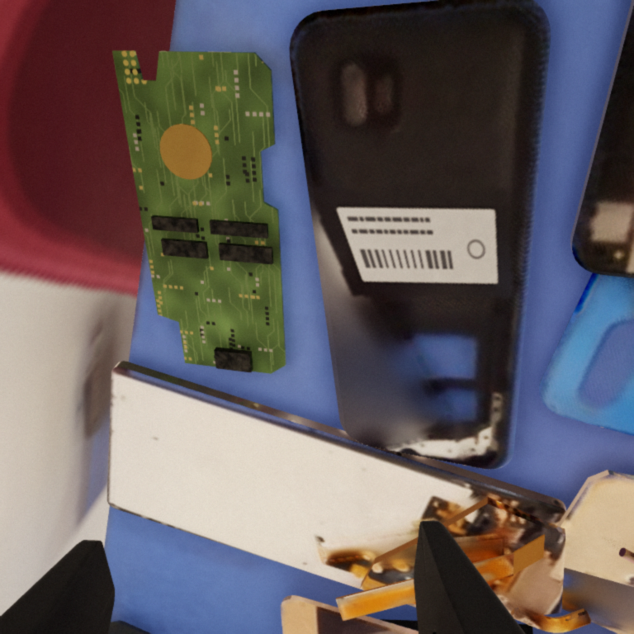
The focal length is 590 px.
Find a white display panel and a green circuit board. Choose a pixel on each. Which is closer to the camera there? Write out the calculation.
White display panel: pixel (219, 487), depth ≈ 22.3 cm
Green circuit board: pixel (209, 276), depth ≈ 18.0 cm
Comparison: 18.0 < 22.3
Answer: green circuit board
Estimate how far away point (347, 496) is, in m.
0.210
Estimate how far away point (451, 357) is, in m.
0.170
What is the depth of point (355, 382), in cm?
18.2
